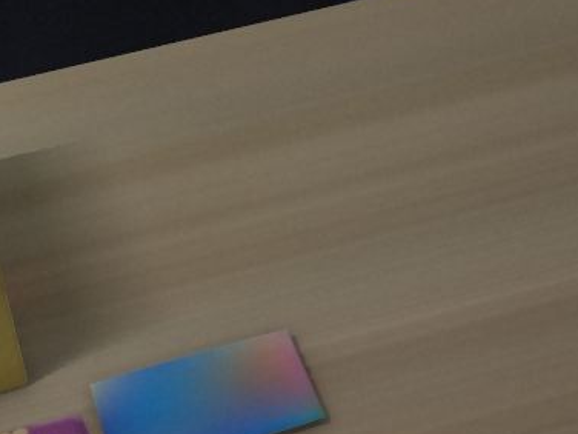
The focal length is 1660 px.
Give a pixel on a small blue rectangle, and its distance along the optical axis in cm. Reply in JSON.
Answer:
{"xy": [134, 431], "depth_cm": 99.7}

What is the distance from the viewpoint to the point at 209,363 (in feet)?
3.400

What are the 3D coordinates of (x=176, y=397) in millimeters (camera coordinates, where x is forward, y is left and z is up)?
(1015, 69, -111)

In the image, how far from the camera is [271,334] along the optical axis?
1056mm

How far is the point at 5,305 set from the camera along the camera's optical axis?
1003 millimetres

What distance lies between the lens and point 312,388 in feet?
3.344

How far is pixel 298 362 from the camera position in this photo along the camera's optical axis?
1.035m

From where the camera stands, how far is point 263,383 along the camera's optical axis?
1.019 metres

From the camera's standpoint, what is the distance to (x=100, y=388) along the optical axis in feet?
3.379

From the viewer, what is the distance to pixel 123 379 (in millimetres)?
1034
